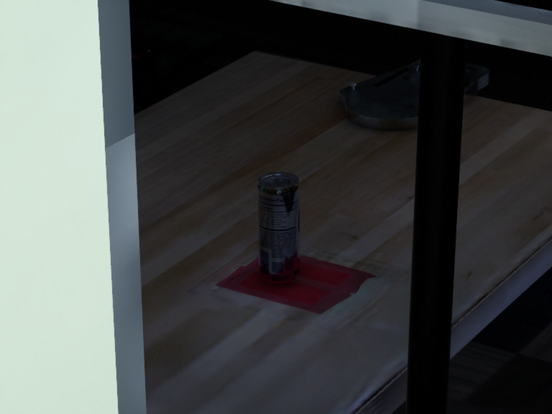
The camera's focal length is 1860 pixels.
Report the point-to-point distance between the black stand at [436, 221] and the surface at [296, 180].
82 cm
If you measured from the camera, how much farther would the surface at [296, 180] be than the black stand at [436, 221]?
81 cm
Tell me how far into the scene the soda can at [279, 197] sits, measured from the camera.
231 cm
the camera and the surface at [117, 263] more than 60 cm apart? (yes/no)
Yes
